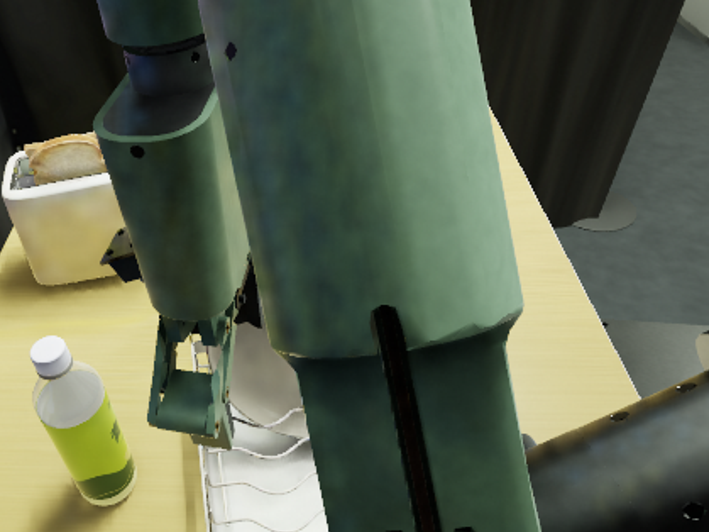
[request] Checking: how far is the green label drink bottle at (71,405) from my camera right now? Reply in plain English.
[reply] The green label drink bottle at (71,405) appears at a camera distance of 45.6cm.
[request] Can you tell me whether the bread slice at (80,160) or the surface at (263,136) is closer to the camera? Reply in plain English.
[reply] Between the bread slice at (80,160) and the surface at (263,136), the one closer to the camera is the surface at (263,136).
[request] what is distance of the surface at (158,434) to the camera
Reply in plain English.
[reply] As far as I can tell, the surface at (158,434) is 62.7cm from the camera.
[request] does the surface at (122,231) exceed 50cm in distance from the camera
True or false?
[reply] False.
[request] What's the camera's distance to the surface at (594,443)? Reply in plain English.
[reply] The depth of the surface at (594,443) is 21.9cm.
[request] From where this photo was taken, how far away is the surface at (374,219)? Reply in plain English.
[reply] In camera coordinates, the surface at (374,219) has a depth of 13.3cm.
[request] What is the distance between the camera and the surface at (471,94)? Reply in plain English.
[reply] From the lens, the surface at (471,94) is about 14.4cm away.
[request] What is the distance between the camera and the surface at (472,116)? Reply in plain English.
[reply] The distance from the camera to the surface at (472,116) is 14.4cm.
